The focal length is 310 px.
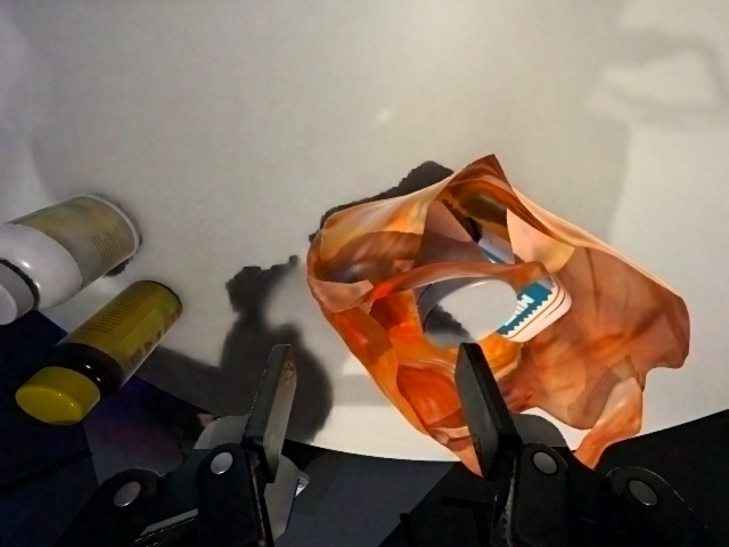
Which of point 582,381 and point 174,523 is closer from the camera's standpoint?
point 174,523

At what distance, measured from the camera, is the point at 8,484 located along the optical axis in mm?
562

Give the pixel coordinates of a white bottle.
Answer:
(83, 223)

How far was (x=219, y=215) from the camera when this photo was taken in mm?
245

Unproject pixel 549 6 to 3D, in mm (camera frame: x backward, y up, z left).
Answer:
(-175, 149, -103)

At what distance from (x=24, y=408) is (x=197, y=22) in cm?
25.8

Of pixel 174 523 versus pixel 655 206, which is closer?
pixel 174 523

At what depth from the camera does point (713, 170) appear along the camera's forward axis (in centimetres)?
21.6

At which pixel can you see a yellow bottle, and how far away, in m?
(139,324), 0.242 m

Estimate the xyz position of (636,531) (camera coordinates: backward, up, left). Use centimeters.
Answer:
(-6.5, -5.3, -5.6)

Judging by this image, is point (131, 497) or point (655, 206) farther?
point (655, 206)

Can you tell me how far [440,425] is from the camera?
26.6 cm

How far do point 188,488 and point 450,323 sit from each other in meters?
0.100

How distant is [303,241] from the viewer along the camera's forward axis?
25.4cm

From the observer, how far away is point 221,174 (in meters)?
0.229

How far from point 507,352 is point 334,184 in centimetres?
21.1

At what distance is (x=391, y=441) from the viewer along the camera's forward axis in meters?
0.394

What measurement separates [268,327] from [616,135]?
12.27 inches

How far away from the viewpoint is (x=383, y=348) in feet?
0.814
